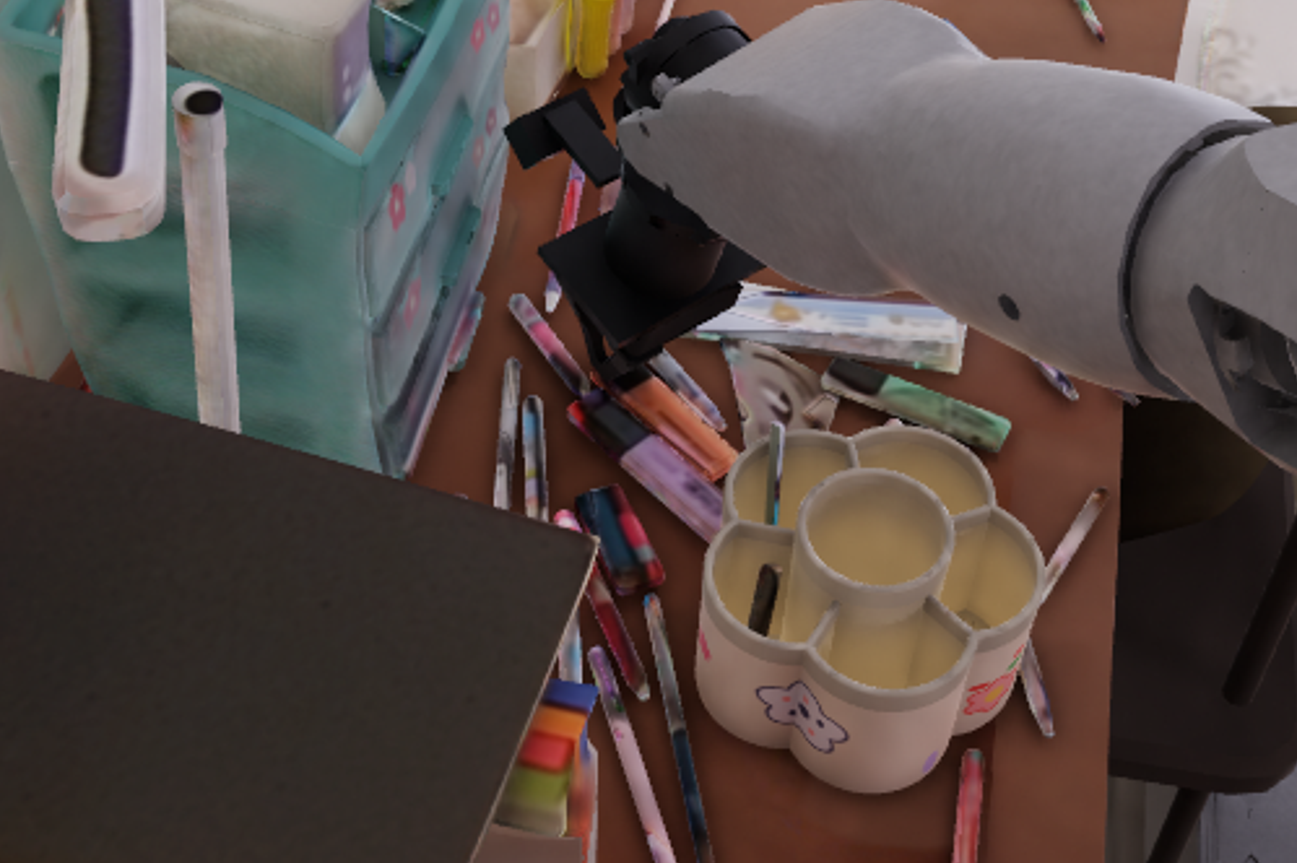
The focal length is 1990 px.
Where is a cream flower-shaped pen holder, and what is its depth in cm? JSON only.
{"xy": [908, 508], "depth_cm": 93.5}
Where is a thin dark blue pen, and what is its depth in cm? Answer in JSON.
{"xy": [666, 682], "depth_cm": 93.4}
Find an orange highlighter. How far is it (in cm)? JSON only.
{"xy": [687, 422], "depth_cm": 104.4}
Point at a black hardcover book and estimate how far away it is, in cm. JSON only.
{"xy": [131, 588], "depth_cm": 56.6}
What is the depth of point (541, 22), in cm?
124.4
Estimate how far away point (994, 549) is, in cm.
95.2
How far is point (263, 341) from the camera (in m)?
0.931
